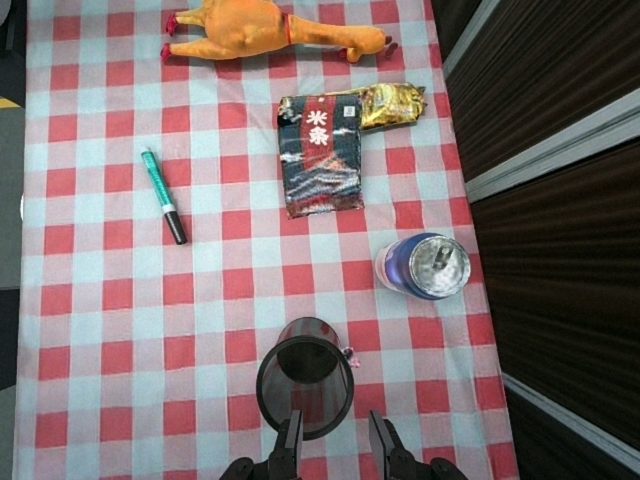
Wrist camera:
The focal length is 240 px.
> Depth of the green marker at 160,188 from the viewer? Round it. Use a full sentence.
The green marker at 160,188 lies at roughly 32 cm from the camera.
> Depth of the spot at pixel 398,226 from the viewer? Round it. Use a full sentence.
The spot at pixel 398,226 lies at roughly 33 cm from the camera.
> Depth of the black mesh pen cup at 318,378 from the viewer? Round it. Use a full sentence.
The black mesh pen cup at 318,378 lies at roughly 31 cm from the camera.
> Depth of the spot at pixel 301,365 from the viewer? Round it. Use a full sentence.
The spot at pixel 301,365 lies at roughly 31 cm from the camera.
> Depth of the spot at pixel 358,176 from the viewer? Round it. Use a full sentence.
The spot at pixel 358,176 lies at roughly 32 cm from the camera.
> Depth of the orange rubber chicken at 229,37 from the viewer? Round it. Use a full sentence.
The orange rubber chicken at 229,37 lies at roughly 31 cm from the camera.
